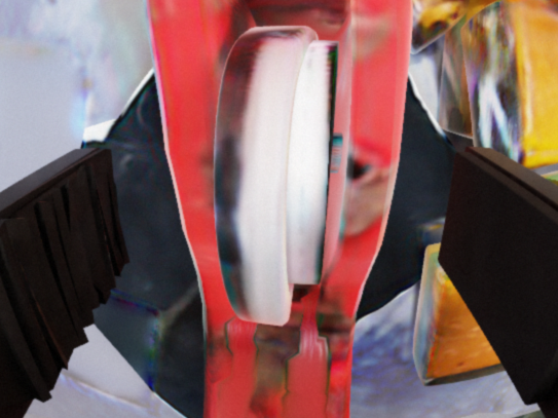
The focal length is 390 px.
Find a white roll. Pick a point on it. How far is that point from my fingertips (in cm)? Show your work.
Where the fingertips would meet: at (283, 209), depth ≈ 8.2 cm
White roll: at (269, 89), depth ≈ 8.0 cm
Ahead = object depth - fingertip depth = 8.0 - 8.2 = -0.2 cm
Right of the fingertips ≈ -0.3 cm
Down from the fingertips ≈ -2.5 cm
Total distance = sqrt(ahead^2 + right^2 + down^2) = sqrt((-0.2)^2 + (-0.3)^2 + (-2.5)^2) = 2.5 cm
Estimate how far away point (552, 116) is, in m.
0.123
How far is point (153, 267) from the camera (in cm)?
21.2
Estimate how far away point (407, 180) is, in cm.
19.9
